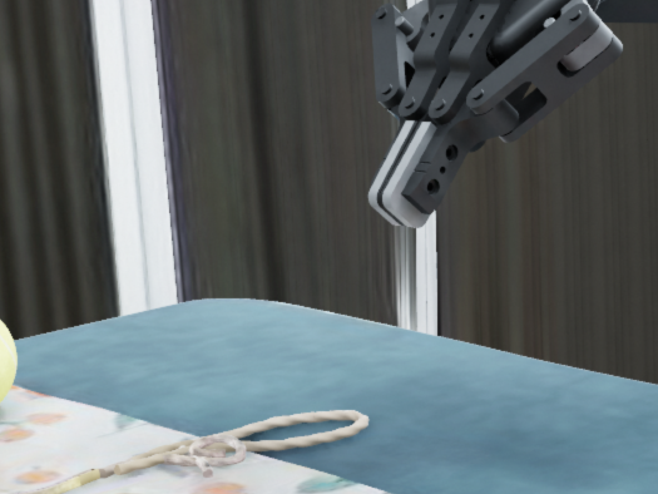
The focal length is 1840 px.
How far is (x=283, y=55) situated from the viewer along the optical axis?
5.498 feet

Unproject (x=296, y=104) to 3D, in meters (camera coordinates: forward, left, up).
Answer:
(1.697, 0.030, 0.131)

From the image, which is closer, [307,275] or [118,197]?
[118,197]

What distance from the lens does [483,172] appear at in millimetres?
2022

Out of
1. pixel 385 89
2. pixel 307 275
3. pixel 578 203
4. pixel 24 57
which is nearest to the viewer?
pixel 385 89

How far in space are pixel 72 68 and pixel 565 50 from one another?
822 mm

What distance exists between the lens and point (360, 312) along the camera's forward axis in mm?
1845

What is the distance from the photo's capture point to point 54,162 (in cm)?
146.5

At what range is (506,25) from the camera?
2.362 ft

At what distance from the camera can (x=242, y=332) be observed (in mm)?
1185

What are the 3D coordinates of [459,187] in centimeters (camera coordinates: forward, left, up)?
(199.5, -14.2, 6.5)

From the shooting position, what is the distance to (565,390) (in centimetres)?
100.3

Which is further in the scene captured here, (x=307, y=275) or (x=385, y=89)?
(x=307, y=275)

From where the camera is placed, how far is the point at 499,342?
2.078 metres

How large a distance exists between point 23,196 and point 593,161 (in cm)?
90.6

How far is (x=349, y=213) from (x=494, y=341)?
337 mm

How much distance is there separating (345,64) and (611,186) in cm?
53.3

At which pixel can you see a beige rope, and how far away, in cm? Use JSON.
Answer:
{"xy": [229, 439], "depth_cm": 92.6}
